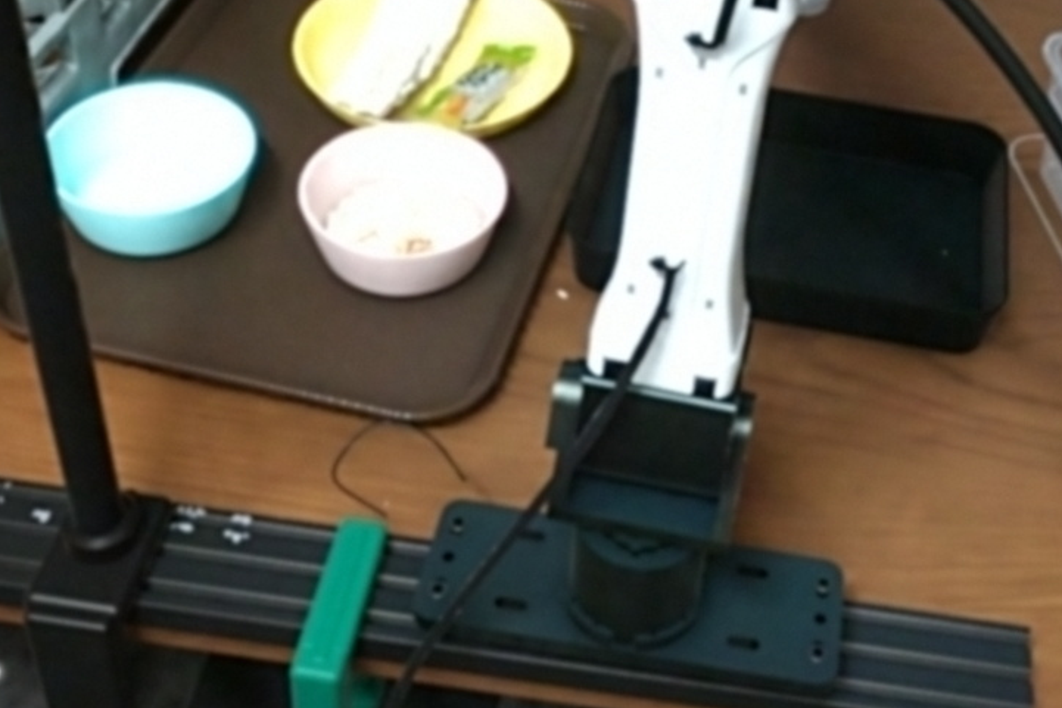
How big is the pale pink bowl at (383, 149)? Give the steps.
True size ≈ 11.5 cm
Edge pixels: (303, 209), (500, 209)
Size in the image = 500 − 303 = 197 px
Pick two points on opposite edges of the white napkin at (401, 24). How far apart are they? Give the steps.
True size ≈ 5.7 cm
Edge pixels: (375, 12), (447, 46)
Size in the image = √((447 − 375)² + (46 − 12)²) = 80 px
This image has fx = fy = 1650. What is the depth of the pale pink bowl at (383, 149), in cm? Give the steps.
Depth = focal length × true size / size in the image = 1650 × 11.5 / 197 = 96.3 cm
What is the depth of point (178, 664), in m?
1.60
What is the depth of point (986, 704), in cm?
79.4
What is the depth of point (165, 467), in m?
0.86
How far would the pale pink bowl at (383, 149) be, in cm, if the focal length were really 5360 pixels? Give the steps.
Depth = focal length × true size / size in the image = 5360 × 11.5 / 197 = 312.9 cm
